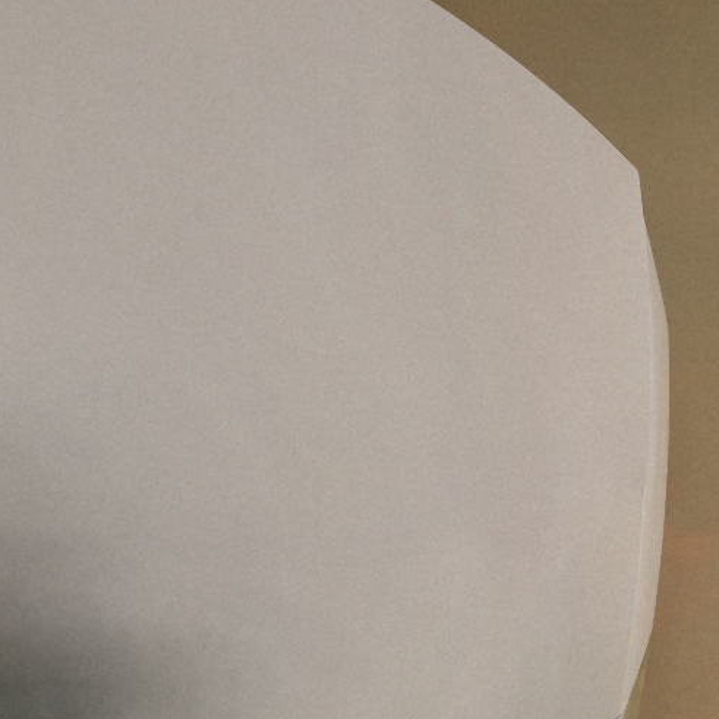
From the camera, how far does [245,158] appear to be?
251 mm

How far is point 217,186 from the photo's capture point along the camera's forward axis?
0.792 ft

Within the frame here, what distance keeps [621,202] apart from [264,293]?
1.175 feet

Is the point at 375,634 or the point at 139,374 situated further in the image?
the point at 375,634

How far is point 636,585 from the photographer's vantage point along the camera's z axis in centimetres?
47.8

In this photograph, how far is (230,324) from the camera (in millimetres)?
239

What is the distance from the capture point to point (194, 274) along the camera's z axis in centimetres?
23.1

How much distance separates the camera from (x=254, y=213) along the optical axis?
25.1cm

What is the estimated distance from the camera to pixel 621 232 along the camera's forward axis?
48.5cm

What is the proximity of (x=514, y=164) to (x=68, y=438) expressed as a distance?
29.5cm

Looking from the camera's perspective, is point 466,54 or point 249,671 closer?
point 249,671

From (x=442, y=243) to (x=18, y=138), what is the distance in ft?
0.653

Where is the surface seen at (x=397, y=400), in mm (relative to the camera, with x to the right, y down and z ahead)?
(17, 18, 291)

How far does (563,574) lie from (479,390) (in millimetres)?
140

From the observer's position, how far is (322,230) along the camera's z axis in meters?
0.272

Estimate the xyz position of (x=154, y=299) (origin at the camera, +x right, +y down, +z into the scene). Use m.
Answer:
(-0.069, -0.022, 0.220)

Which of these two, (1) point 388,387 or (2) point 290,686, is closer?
(2) point 290,686
